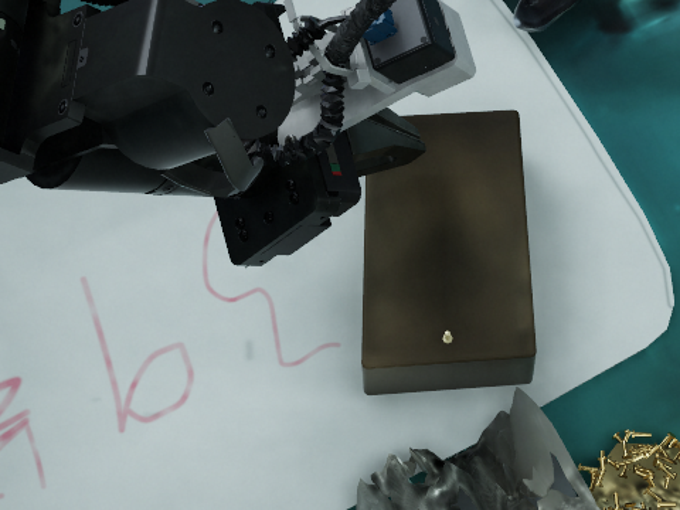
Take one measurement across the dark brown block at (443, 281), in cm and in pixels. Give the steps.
Physical size ~ 13.1 cm
Edge pixels: (431, 113), (451, 389)
Apparent size = sqrt((451 - 431)**2 + (389 - 113)**2) = 277 px
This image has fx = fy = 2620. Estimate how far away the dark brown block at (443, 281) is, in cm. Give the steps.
Distance from the camera = focal length * physical size / apparent size = 2620 * 13.1 / 277 = 123.9 cm
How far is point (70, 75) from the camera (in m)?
1.033
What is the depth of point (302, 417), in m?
1.242
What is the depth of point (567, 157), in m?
1.288
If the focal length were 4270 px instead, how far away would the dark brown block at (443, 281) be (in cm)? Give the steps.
Distance from the camera = focal length * physical size / apparent size = 4270 * 13.1 / 277 = 201.9 cm
